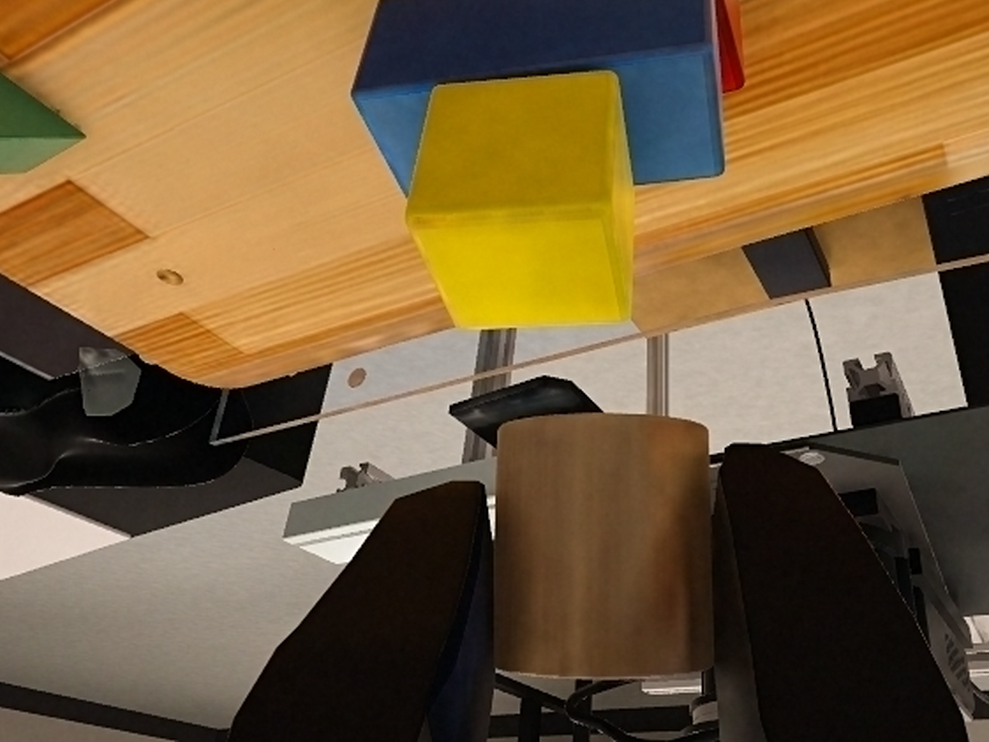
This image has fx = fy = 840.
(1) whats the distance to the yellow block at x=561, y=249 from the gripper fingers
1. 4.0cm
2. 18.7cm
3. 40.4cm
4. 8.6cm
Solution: 1
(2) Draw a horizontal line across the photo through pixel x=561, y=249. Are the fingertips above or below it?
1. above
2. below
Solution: 2
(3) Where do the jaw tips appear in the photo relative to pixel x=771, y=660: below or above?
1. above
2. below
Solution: 1
